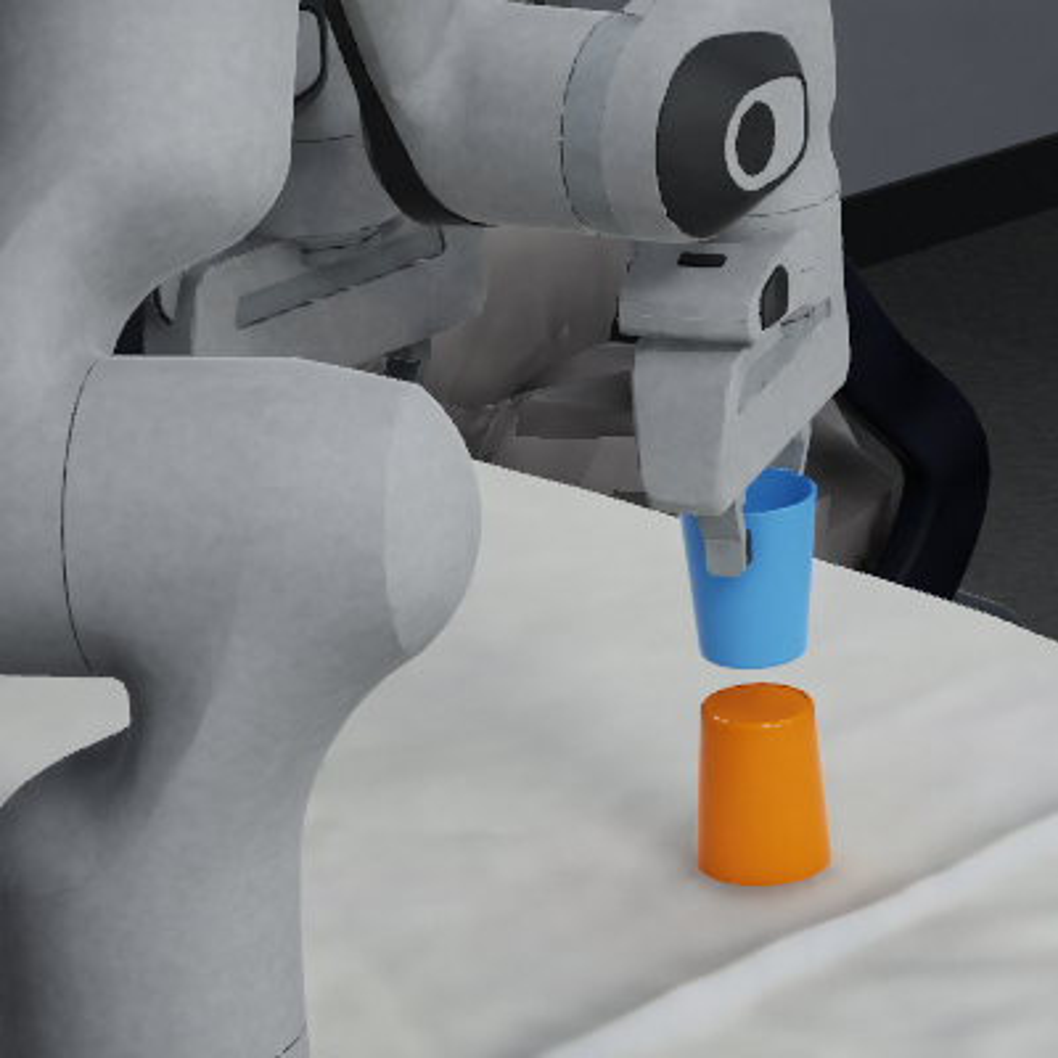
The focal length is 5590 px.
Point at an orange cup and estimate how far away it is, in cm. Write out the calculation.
Pixel: (739, 741)
Edge pixels: (764, 682), (764, 886)
Apparent size = 886 - 682 = 204 px
Physical size ≈ 9.6 cm
Distance from the camera = focal length · physical size / apparent size = 5590 · 9.6 / 204 = 263.1 cm
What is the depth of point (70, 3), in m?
1.888
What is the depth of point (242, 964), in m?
1.926
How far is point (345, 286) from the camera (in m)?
2.614
